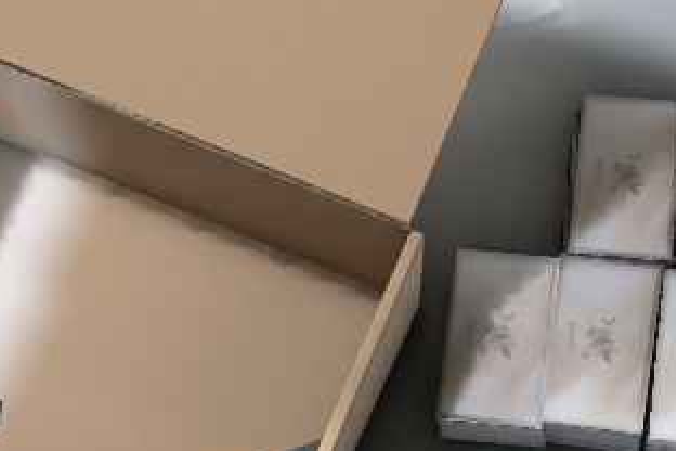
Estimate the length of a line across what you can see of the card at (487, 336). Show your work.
Actual size ≈ 5.0 cm
Edge pixels: (446, 332), (550, 344)
Size in the image = √((550 − 446)² + (344 − 332)²) = 105 px
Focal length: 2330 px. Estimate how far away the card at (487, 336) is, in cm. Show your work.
Distance = focal length × actual size / size in the image = 2330 × 5.0 / 105 = 111.0 cm
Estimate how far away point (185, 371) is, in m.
1.149
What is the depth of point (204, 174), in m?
1.134
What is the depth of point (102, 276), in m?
1.168
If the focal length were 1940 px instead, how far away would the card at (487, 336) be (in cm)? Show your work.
Distance = focal length × actual size / size in the image = 1940 × 5.0 / 105 = 92.4 cm
